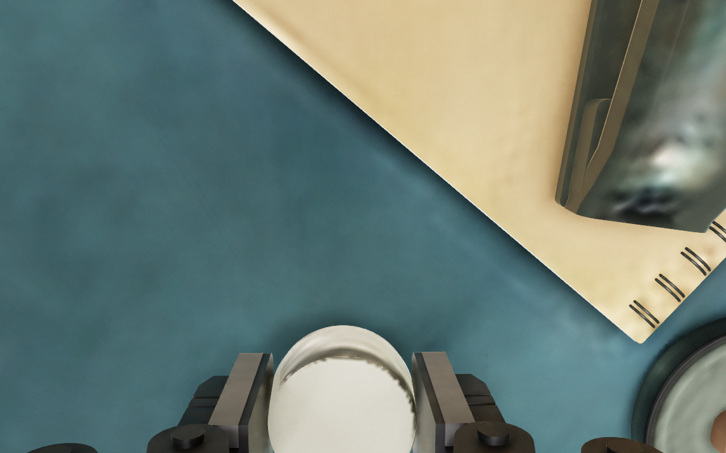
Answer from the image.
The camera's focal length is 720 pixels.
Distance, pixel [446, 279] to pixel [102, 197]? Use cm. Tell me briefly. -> The estimated distance from pixel [102, 197] to pixel [446, 279] is 8.5 centimetres.
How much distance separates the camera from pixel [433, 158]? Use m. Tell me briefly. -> The distance from the camera to pixel [433, 158] is 0.162 metres.
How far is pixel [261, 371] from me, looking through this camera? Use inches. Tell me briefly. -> Pixel [261, 371] appears at a camera distance of 5.5 inches.
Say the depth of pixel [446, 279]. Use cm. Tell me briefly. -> Seen from the camera, pixel [446, 279] lies at a depth of 17.7 centimetres.
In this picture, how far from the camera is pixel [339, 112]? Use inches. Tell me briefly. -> Pixel [339, 112] has a depth from the camera of 6.7 inches.
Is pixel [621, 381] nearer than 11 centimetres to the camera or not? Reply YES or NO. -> NO
